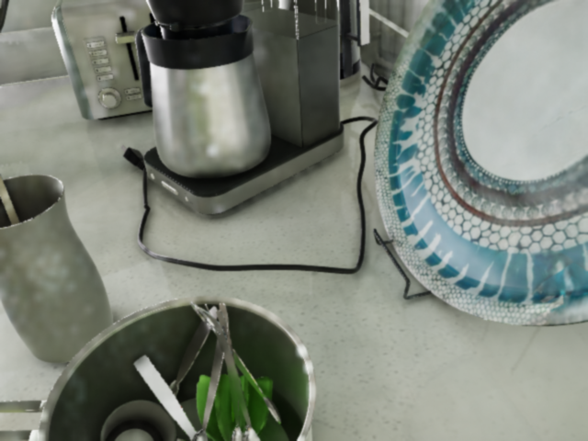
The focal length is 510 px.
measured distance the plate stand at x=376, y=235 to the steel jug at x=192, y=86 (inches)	10.7
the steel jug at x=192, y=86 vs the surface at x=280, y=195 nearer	steel jug at x=192, y=86
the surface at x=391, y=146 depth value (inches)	25.0
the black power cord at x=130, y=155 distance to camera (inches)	30.1
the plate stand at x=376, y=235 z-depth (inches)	22.0
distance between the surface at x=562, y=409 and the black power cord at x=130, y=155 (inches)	24.9
